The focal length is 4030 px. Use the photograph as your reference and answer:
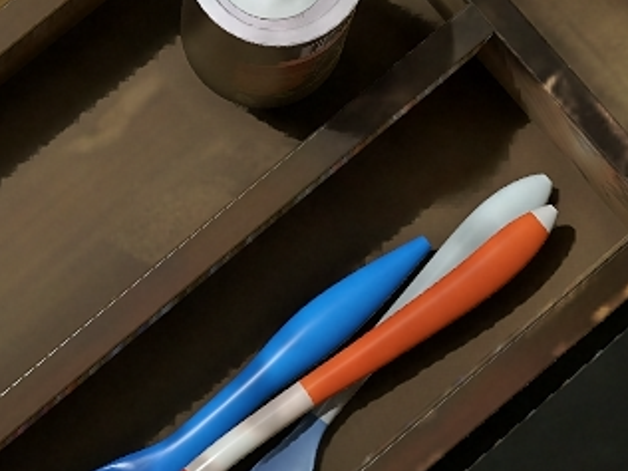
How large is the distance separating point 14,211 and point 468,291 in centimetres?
11.3

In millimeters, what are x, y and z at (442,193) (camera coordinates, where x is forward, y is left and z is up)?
(993, -32, 10)

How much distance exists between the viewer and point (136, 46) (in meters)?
0.994

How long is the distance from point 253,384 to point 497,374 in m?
0.065

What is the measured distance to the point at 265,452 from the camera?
98.2cm

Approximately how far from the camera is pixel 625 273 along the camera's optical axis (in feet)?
3.123

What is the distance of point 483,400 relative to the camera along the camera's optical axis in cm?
94.6

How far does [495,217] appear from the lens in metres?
0.986

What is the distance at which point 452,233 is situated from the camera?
3.253 ft

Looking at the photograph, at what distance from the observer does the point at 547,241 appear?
992 millimetres

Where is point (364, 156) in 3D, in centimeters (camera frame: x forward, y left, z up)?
(99.3, -1.2, 2.0)

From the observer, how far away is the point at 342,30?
0.934 metres

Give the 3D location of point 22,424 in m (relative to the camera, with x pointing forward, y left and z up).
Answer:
(0.940, 0.068, -0.044)

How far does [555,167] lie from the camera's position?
99.5cm
